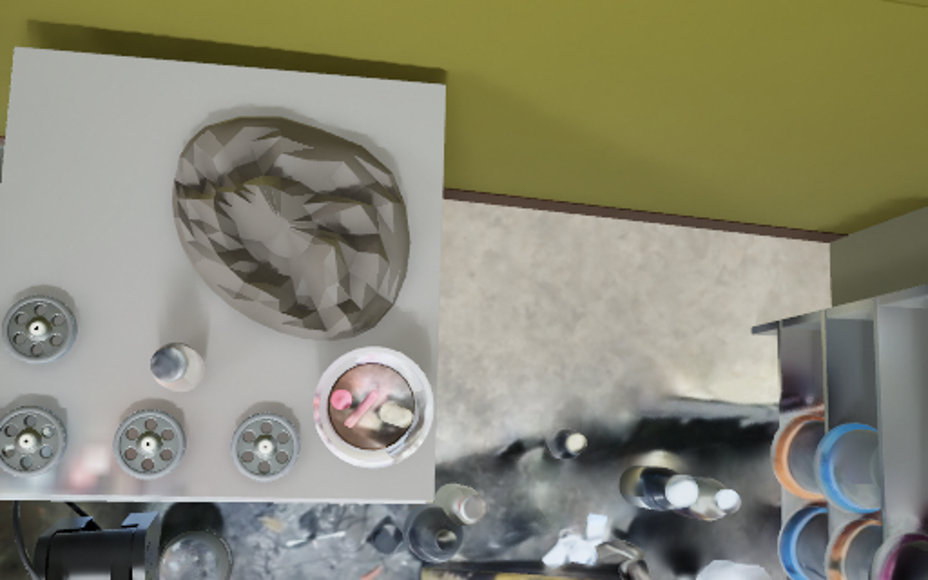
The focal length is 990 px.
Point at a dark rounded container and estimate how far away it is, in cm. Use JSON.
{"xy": [430, 546], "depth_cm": 118.5}
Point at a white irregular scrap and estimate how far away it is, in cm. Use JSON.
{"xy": [566, 544], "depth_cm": 131.9}
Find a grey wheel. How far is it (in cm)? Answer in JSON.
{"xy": [285, 466], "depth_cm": 79.1}
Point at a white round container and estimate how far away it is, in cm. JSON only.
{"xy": [336, 444], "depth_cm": 77.4}
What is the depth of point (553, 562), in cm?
131.2
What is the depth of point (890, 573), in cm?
103.9
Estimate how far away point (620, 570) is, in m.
1.310
